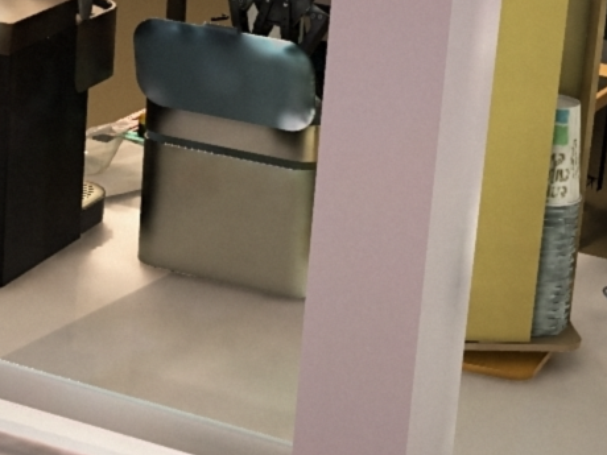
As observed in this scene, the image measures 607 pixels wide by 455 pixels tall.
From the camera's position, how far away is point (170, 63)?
273.3 centimetres

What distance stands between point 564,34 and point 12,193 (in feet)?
2.264

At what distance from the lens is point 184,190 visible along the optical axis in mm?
2795

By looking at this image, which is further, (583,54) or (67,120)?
(67,120)

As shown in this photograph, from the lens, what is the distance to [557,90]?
2.506m

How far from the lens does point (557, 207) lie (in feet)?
8.419

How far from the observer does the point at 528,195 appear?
2.541 meters

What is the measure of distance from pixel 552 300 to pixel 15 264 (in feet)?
2.134

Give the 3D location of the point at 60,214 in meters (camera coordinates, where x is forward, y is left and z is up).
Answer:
(2.851, 0.304, 0.017)

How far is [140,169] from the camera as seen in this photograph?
127.18 inches

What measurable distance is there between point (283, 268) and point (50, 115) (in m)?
0.338

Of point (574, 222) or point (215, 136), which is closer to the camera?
point (574, 222)

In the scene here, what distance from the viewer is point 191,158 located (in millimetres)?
2778

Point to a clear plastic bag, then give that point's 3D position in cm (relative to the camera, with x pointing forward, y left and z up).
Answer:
[96, 157], at (315.0, 28.5, 9.7)

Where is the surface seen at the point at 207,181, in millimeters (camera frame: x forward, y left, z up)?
(2778, 117, 56)

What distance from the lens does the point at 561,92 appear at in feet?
8.591

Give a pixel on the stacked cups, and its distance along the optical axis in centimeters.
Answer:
[548,305], 259.8 centimeters

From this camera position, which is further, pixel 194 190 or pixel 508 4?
pixel 194 190

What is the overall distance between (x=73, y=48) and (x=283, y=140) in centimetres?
29.3
